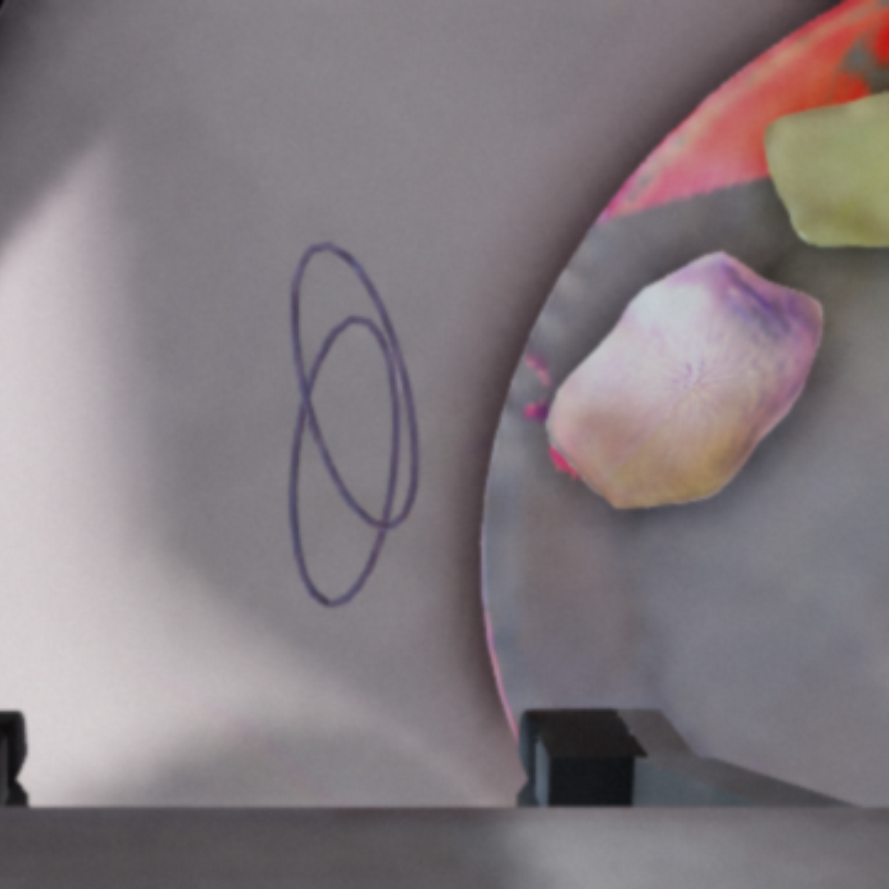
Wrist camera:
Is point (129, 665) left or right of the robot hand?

left

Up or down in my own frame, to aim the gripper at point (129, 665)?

down

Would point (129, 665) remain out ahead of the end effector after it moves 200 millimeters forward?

no

